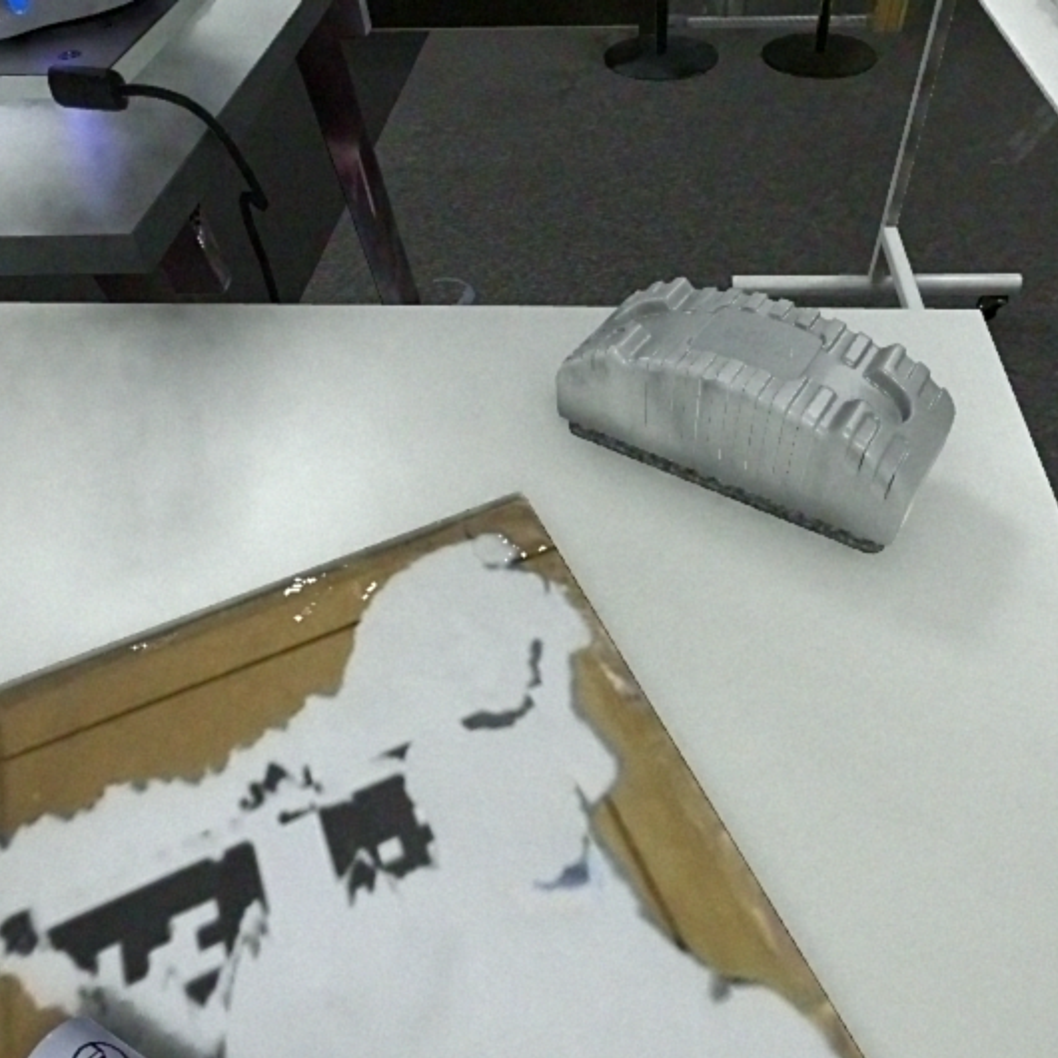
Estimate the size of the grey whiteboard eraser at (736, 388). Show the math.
Actual size ≈ 12.9 cm
Endpoints: (593, 331), (932, 468)
Apparent size = √((932 - 593)² + (468 - 331)²) = 366 px
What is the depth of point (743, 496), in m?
0.300
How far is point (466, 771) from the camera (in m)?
0.236
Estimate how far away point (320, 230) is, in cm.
186.6
